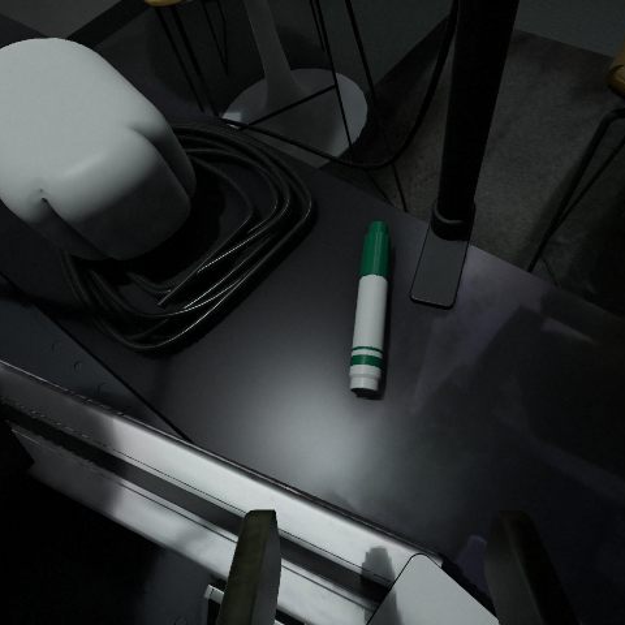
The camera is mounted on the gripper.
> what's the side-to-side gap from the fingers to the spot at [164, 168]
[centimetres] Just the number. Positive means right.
-12.4
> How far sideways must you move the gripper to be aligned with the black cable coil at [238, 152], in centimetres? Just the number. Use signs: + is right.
-9.9
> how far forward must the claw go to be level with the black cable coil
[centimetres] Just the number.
28.4
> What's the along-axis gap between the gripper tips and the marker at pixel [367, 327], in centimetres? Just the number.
14.3
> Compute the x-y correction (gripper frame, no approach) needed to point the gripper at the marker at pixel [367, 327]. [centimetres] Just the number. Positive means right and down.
0.2, 2.3
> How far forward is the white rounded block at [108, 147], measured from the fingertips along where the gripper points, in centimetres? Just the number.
18.1
